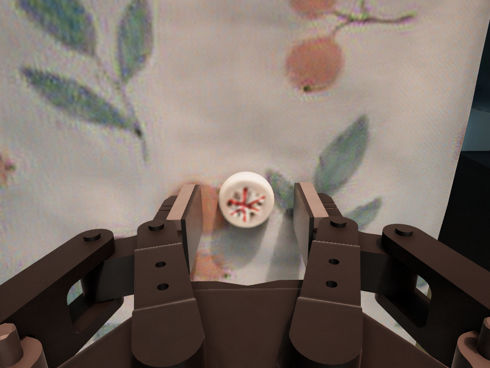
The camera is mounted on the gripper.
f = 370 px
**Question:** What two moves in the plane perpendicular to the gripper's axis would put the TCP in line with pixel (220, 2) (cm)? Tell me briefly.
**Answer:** The gripper should go 1.0 centimetres left and 8.1 centimetres up.

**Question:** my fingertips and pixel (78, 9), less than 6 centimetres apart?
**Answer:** no

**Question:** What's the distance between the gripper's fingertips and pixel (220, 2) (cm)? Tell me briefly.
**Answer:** Looks like 8.2 centimetres.

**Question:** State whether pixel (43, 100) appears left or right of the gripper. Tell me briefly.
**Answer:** My answer: left.

